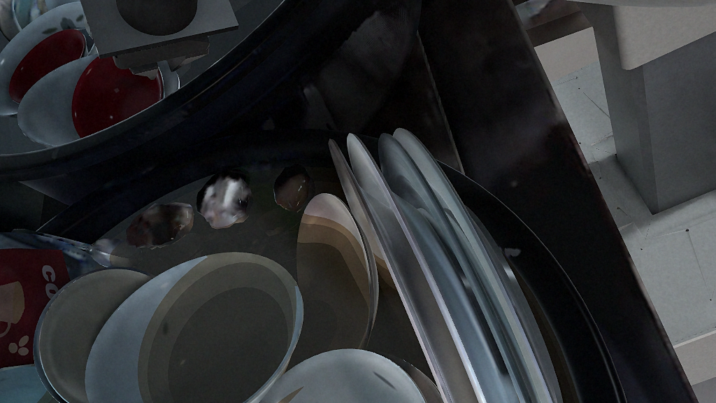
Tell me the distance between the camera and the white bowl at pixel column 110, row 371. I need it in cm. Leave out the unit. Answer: 45.7
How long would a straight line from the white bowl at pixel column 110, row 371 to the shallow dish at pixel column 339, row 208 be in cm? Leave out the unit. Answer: 19.0
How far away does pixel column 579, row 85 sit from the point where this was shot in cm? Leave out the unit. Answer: 114.2
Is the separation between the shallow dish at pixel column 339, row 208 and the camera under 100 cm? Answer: yes
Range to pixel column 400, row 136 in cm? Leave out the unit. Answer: 37.3
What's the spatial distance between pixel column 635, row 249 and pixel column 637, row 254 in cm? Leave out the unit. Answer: 0.8
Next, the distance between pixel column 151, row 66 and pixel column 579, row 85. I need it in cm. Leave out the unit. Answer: 83.0
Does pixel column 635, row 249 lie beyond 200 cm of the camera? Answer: no
